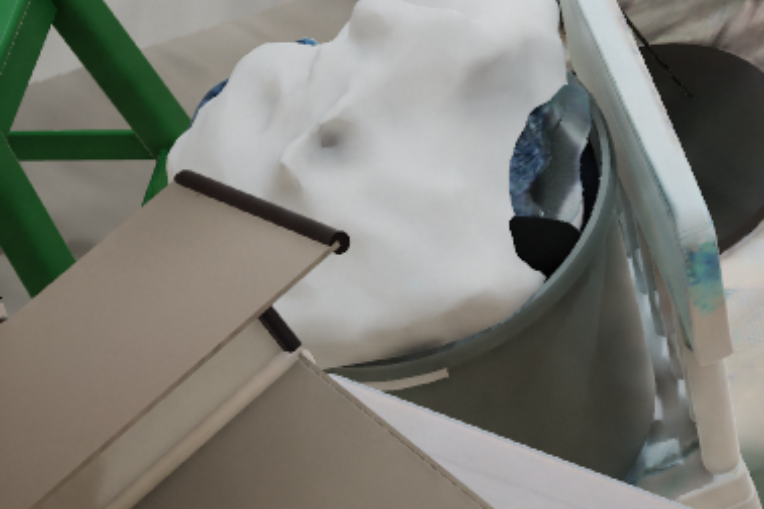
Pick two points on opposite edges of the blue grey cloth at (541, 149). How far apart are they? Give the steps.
Real size ≈ 5.2 cm
Opposite edges: (515, 146), (581, 155)
Size in pixels = √((581 − 515)² + (155 − 146)²) = 67 px
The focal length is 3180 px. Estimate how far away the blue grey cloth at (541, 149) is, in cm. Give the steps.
Depth = focal length × real size ÷ size in pixels = 3180 × 5.2 ÷ 67 = 246.8 cm
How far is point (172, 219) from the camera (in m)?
1.735
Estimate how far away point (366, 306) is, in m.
2.371
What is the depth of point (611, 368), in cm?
256.5
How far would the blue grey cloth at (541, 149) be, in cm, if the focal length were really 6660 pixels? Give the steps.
Depth = focal length × real size ÷ size in pixels = 6660 × 5.2 ÷ 67 = 516.9 cm
